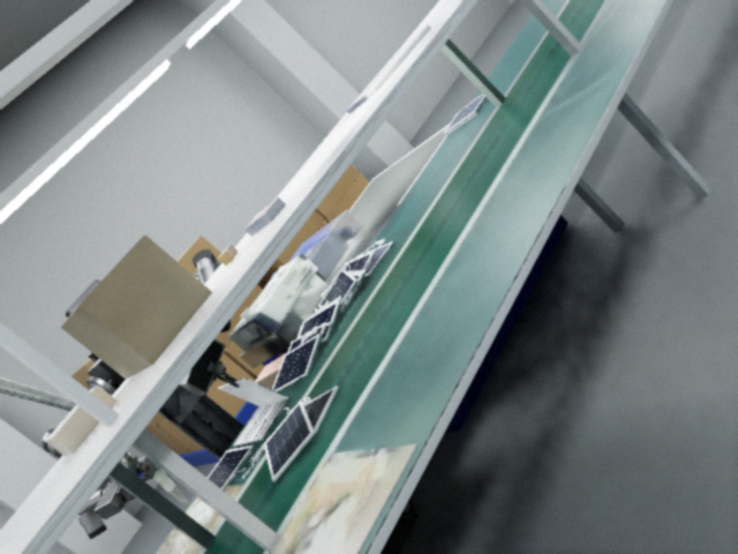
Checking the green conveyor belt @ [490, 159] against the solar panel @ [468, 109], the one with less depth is the green conveyor belt.
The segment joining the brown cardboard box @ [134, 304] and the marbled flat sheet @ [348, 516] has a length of 2.3ft.
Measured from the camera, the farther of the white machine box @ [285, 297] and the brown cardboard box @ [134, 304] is the white machine box.
